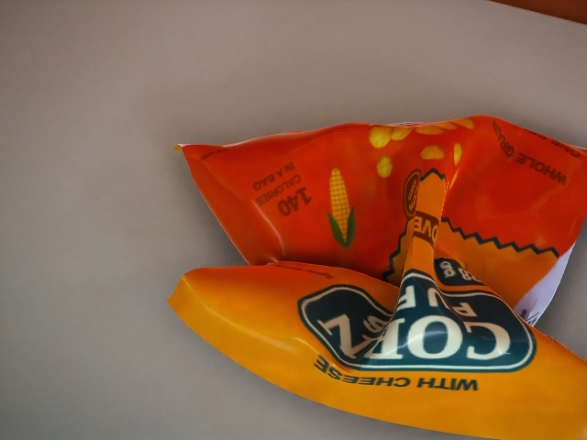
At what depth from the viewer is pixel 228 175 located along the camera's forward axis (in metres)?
0.388

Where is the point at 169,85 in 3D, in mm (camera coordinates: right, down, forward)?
(-37, -40, 447)

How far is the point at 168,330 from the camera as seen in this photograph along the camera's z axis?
407 millimetres

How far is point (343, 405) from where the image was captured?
35.1cm

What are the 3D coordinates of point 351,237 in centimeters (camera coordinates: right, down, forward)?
(1.5, 0.5, 37.7)

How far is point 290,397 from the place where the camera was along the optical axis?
39.5 cm

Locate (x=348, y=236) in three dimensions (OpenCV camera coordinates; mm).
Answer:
(14, 4, 377)

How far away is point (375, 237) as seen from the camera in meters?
0.374

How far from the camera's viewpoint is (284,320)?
0.345m

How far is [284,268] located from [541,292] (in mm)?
68

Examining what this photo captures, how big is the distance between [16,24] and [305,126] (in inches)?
3.88

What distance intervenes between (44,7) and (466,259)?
168 mm

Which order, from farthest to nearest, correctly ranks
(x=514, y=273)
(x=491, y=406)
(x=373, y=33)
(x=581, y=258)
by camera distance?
(x=373, y=33), (x=581, y=258), (x=514, y=273), (x=491, y=406)

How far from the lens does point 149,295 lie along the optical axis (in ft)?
1.353

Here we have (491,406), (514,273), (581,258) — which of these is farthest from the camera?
(581,258)

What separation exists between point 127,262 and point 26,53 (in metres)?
0.082

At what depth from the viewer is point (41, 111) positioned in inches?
17.51

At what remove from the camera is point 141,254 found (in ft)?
1.375

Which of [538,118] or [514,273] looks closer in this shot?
[514,273]

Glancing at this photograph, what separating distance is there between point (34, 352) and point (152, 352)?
33 mm

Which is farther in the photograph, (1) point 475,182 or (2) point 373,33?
(2) point 373,33
